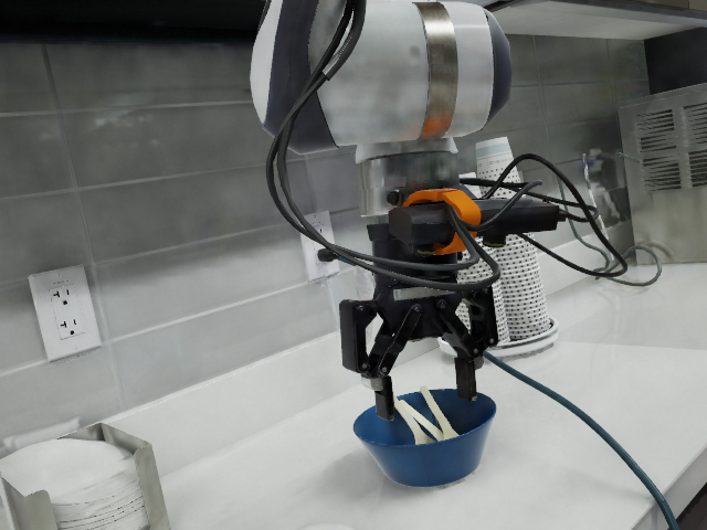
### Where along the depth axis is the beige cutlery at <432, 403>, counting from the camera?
84.6 centimetres

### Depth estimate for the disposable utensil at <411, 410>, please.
84.8 centimetres

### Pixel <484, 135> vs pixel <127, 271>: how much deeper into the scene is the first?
57.4 centimetres

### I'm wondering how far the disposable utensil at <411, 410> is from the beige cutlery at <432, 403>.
2.9 centimetres

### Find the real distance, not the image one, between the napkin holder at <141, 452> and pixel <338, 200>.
59.7 centimetres

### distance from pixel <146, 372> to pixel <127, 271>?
14.7 centimetres

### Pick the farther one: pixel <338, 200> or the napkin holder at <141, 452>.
pixel <338, 200>

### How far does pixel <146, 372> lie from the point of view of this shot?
92.2 centimetres

